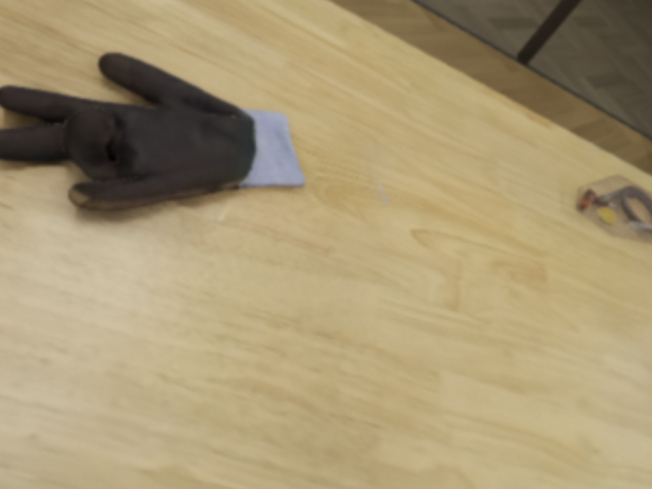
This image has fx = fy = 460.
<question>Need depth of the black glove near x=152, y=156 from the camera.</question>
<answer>30.5 centimetres</answer>
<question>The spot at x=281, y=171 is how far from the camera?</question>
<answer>34.7 centimetres</answer>
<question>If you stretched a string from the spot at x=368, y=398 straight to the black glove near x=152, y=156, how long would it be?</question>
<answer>20.6 centimetres</answer>
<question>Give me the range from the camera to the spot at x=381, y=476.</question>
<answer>25.8 centimetres</answer>
